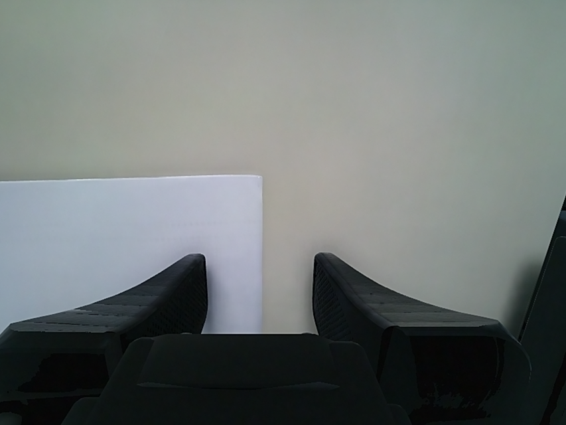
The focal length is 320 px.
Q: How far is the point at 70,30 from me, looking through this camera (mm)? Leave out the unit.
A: 102
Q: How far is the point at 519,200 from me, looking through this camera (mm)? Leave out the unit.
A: 132
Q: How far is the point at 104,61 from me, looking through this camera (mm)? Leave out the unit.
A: 106
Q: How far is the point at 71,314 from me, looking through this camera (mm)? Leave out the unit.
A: 62
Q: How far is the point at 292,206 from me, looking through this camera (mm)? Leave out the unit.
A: 126
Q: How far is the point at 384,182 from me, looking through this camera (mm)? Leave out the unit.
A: 126
